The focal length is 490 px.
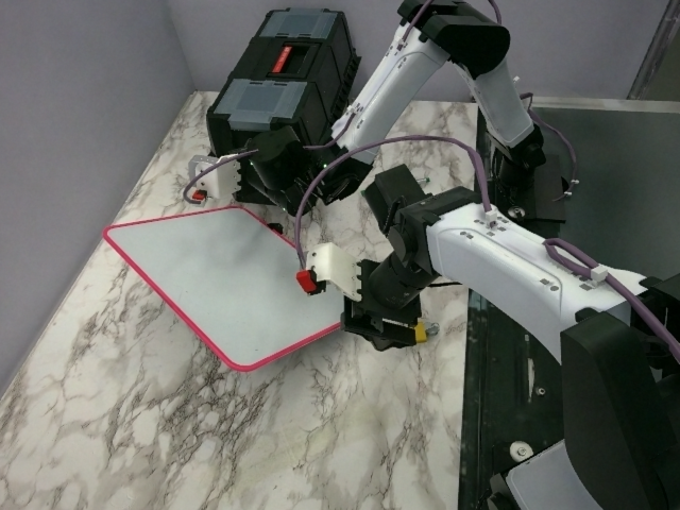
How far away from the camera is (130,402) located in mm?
747

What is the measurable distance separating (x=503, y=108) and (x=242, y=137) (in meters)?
0.43

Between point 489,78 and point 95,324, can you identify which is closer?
point 489,78

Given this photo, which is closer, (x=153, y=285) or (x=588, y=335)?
(x=588, y=335)

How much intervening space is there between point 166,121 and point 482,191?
0.97 m

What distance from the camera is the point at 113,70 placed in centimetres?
96.8

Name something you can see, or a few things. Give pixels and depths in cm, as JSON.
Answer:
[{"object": "whiteboard", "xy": [253, 304], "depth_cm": 70.0}]

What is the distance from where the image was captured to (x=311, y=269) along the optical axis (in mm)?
555

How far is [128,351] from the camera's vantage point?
80.3 cm

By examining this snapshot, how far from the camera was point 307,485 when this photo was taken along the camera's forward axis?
654mm

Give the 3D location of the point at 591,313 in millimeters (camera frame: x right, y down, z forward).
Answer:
(142, 33, 275)

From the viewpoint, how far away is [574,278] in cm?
30.8

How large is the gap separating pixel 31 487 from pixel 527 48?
120.3 centimetres

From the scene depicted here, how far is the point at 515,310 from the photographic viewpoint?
0.35 meters

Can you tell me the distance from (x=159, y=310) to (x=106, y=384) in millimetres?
144

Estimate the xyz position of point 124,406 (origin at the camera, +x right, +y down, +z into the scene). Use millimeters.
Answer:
(-329, 232, 744)

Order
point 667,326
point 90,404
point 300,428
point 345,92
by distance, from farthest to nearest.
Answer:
point 345,92
point 90,404
point 300,428
point 667,326

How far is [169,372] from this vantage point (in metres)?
0.77
